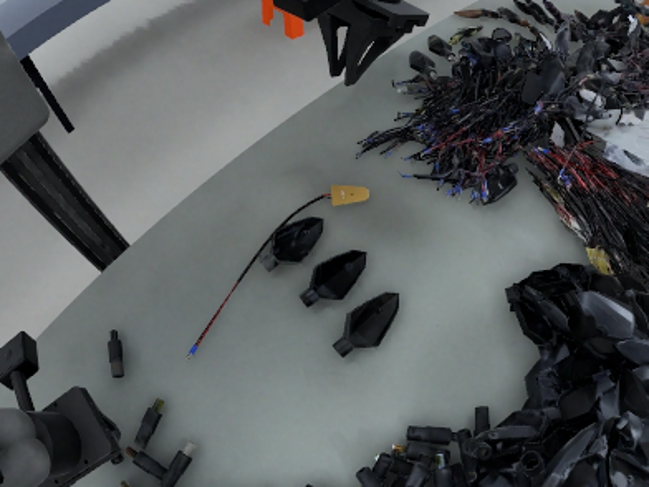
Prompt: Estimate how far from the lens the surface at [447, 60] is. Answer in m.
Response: 0.645

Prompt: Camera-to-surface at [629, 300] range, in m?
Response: 0.335

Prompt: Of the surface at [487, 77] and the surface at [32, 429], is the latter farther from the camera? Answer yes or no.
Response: No.

